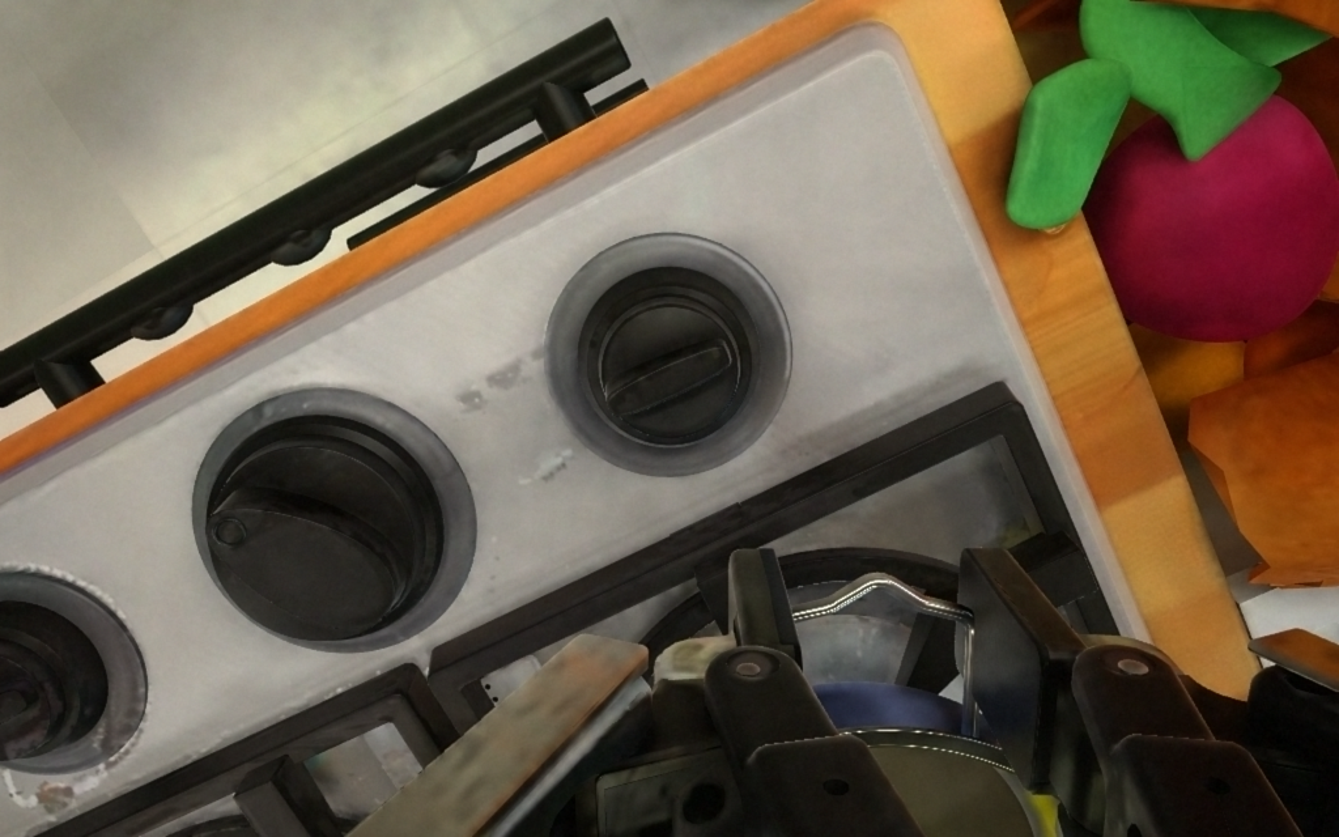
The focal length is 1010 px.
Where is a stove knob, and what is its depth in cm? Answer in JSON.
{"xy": [657, 335], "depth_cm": 18.9}
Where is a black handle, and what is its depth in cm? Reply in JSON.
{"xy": [141, 317], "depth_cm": 27.9}
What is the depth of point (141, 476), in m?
0.21
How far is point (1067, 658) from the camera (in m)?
0.13
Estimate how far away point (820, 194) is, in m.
0.20
